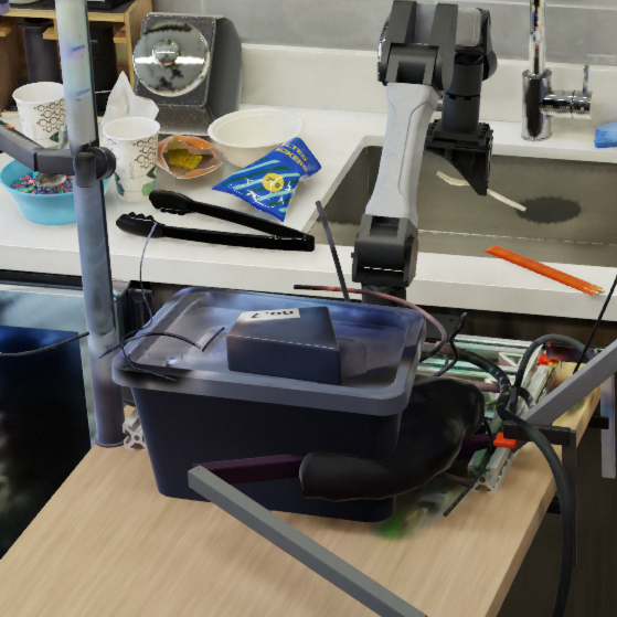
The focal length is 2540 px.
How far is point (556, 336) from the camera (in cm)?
337.3
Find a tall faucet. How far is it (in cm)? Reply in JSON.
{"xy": [568, 106], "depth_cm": 406.8}
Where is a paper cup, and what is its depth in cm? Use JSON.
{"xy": [130, 157], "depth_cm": 390.3}
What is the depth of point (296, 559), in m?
2.922
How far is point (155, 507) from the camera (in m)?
3.189
